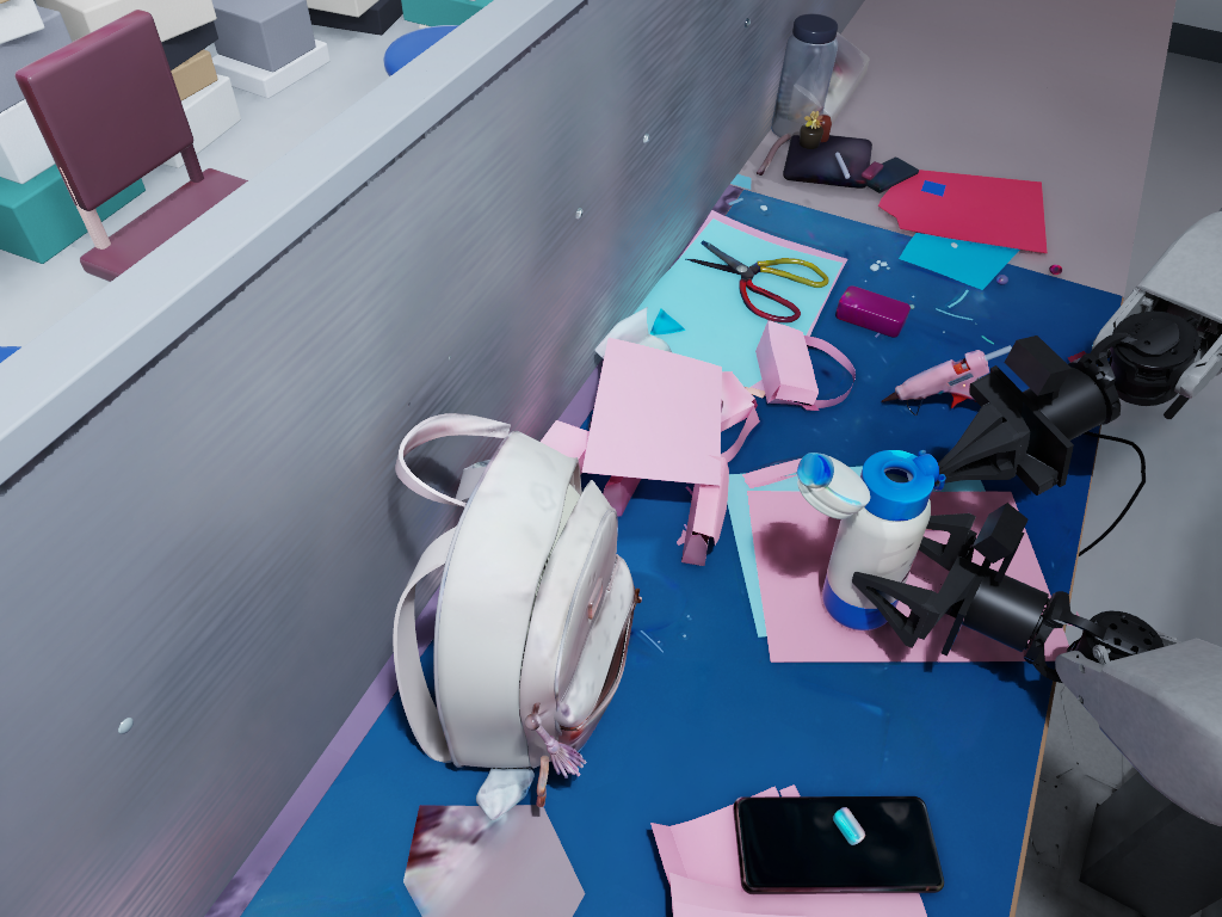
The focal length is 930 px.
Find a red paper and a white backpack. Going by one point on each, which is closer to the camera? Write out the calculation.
Red paper: pixel (988, 211), depth ≈ 141.6 cm
White backpack: pixel (500, 644), depth ≈ 66.2 cm
Compare the depths: 66.2 < 141.6
Closer to the camera: white backpack
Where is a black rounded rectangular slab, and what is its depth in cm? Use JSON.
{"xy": [857, 160], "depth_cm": 148.9}
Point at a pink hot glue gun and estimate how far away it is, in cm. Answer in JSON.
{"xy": [937, 381], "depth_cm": 108.7}
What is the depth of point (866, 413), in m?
1.133
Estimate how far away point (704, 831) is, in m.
0.793
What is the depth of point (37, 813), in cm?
52.7
